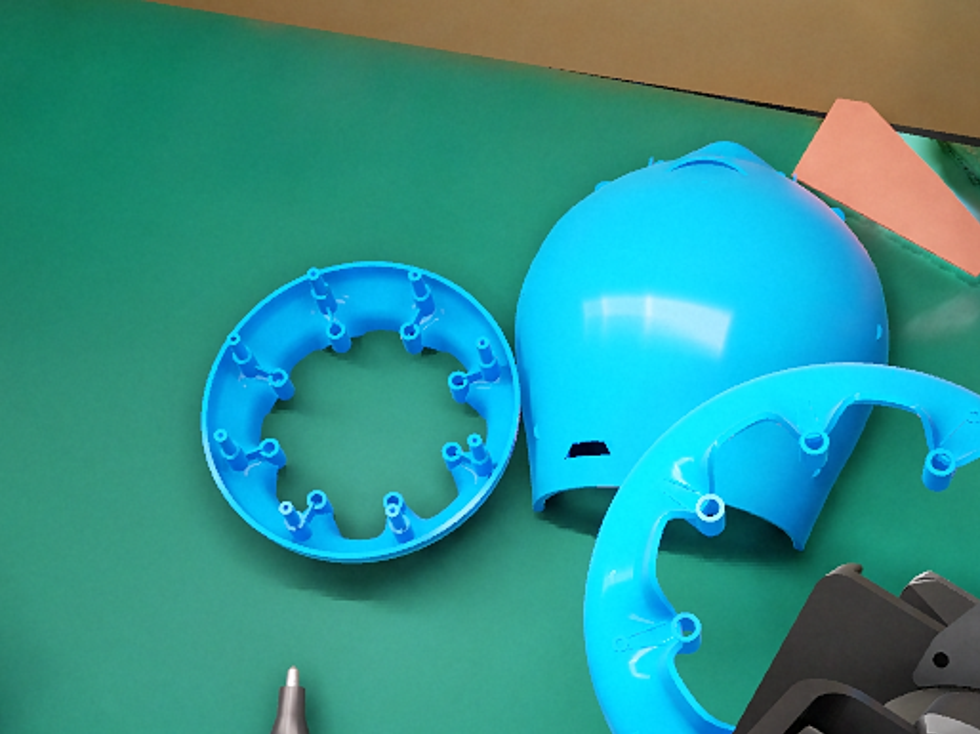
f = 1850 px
Query: gripper aperture needed for the blue plastic ring at pixel <374, 286>?
(A) 5 cm
(B) 2 cm
(C) 11 cm
Result: C
